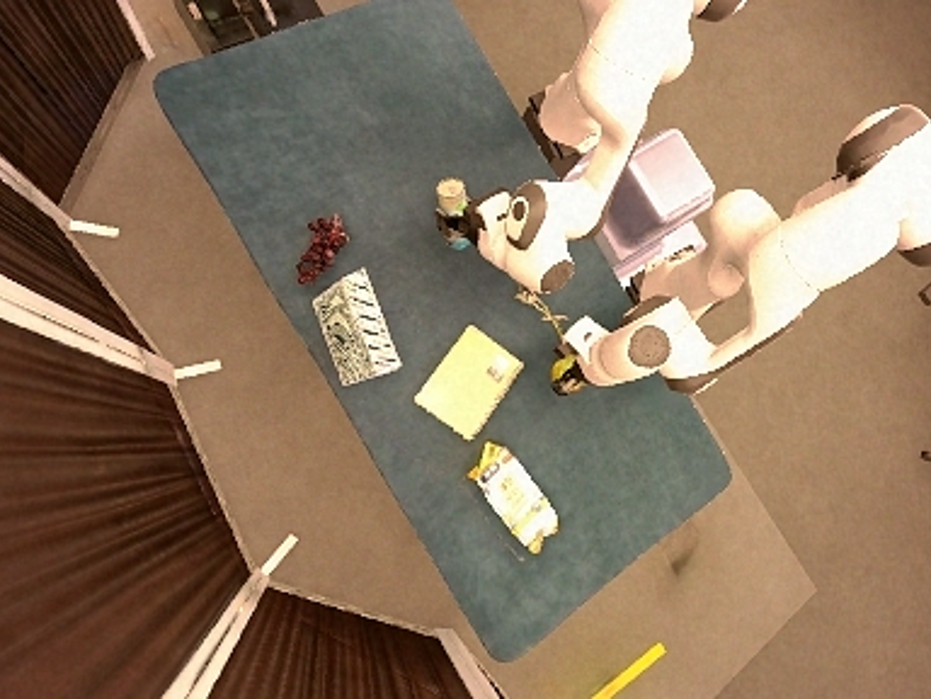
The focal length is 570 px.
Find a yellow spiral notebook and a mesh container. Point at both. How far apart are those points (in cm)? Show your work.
Yellow spiral notebook: pixel (464, 396), depth ≈ 120.4 cm
Mesh container: pixel (335, 299), depth ≈ 111.0 cm
Gap in the image plane ≈ 31.7 cm
Depth gap = 120.4 - 111.0 = 9.4 cm
Total distance = sqrt(gap in the image plane^2 + depth gap^2) = sqrt(31.7^2 + 9.4^2) = 33.1 cm
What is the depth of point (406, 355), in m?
1.196
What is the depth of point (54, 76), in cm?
145.7
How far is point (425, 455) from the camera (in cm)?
117.2
